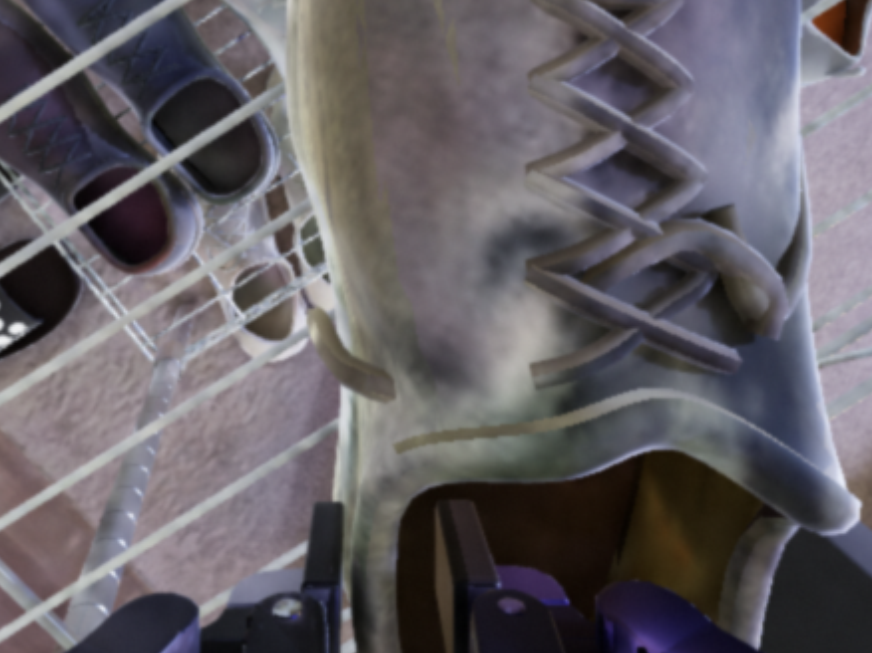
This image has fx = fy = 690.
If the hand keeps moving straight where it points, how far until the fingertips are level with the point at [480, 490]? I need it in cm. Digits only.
2.2

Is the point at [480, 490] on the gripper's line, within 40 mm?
Yep

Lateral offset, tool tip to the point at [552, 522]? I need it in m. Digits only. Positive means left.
-0.043

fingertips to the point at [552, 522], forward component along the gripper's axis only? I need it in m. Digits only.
0.026

